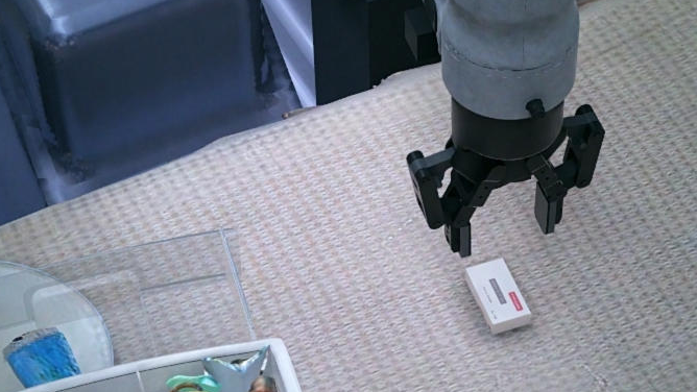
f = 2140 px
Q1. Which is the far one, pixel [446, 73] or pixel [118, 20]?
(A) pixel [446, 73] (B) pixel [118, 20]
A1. B

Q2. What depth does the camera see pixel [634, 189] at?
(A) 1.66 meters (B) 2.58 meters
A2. A

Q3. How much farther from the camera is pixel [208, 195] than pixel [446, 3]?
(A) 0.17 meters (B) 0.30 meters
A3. B

